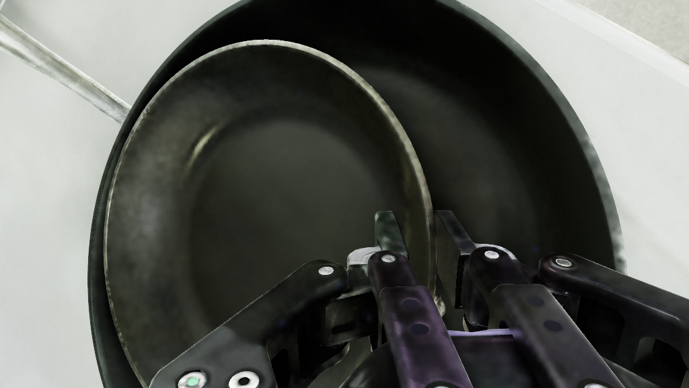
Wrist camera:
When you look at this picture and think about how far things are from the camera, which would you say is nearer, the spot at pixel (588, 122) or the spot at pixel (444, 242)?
The spot at pixel (444, 242)
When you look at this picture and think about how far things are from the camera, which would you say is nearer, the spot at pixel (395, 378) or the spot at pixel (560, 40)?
The spot at pixel (395, 378)
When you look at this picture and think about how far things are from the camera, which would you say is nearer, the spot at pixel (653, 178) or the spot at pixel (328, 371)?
The spot at pixel (653, 178)
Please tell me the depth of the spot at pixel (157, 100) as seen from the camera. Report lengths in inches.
About 9.6 inches
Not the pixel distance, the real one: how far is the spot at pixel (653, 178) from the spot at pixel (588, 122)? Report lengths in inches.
About 1.3 inches
